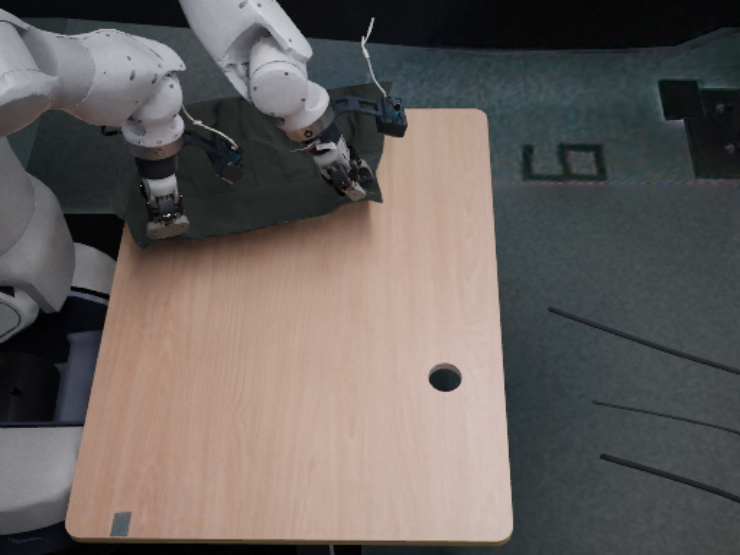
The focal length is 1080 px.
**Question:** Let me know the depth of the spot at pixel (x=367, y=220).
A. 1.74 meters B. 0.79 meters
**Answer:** A

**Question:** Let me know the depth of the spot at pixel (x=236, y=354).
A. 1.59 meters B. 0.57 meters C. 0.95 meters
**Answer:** A

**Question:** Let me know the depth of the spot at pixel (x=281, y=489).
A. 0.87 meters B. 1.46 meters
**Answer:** B

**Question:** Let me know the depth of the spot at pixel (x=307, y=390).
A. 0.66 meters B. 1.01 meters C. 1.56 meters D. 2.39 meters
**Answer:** C

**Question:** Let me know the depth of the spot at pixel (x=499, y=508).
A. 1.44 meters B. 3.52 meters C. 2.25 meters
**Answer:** A

